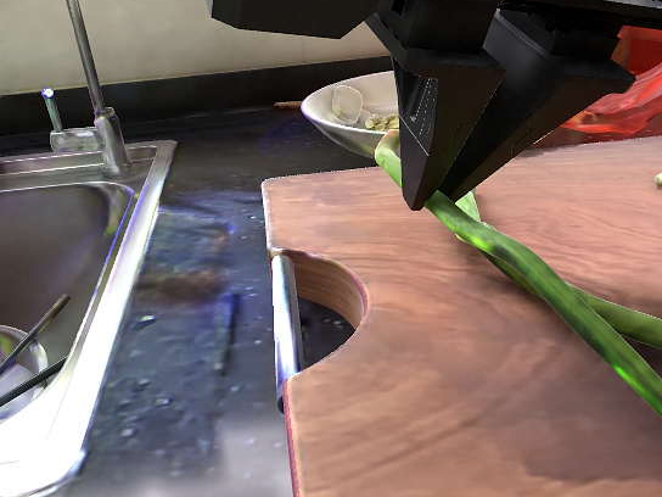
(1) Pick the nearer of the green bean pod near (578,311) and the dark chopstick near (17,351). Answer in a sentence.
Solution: Of the green bean pod near (578,311) and the dark chopstick near (17,351), the one in front from the camera's view is the green bean pod.
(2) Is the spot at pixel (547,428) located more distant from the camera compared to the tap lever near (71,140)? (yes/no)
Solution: no
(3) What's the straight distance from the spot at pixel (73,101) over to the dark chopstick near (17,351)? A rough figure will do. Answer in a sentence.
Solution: The distance of the spot at pixel (73,101) from the dark chopstick near (17,351) is about 26 cm.
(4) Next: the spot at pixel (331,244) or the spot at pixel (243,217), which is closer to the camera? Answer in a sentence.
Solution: Measured from the camera, the closer of the spot at pixel (331,244) and the spot at pixel (243,217) is the spot at pixel (331,244).
